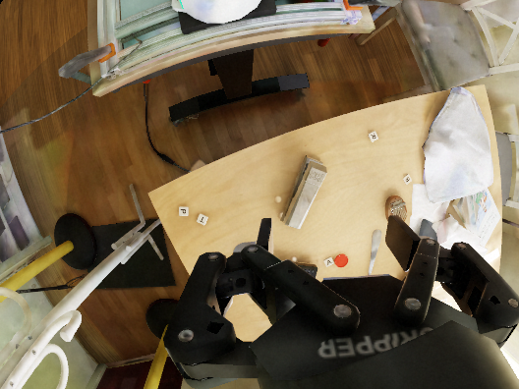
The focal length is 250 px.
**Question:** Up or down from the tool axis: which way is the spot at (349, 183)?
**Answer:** Down.

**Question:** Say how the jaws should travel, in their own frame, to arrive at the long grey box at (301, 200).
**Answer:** Left: 0.003 metres, down: 0.079 metres, forward: 0.261 metres.

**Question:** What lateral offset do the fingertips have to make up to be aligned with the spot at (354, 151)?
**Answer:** Right: 0.108 metres.

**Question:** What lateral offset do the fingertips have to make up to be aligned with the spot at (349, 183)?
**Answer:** Right: 0.100 metres.

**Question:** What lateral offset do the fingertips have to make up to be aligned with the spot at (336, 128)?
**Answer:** Right: 0.070 metres.

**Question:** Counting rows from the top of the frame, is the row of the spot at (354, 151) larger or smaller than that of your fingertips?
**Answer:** Smaller.

